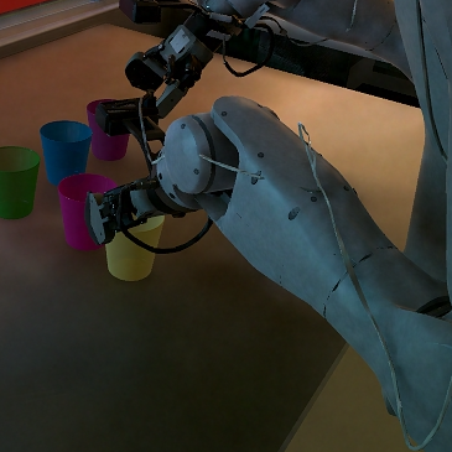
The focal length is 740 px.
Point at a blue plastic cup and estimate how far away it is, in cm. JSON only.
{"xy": [67, 144], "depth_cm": 108.2}
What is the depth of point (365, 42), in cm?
103.5
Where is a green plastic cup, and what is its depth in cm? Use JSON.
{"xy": [21, 180], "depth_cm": 100.2}
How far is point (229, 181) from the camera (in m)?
0.685
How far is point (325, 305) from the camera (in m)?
0.584
